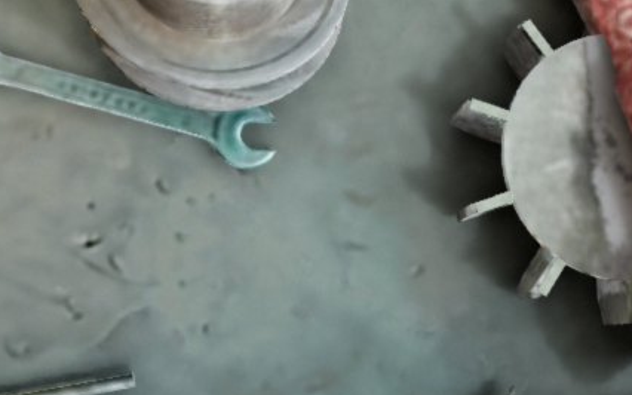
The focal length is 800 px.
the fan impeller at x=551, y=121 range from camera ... 28 centimeters.
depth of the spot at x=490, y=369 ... 29 centimeters.
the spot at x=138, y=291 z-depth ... 28 centimeters.
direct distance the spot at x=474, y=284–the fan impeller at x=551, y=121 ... 7 centimeters.
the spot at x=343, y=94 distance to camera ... 30 centimeters.
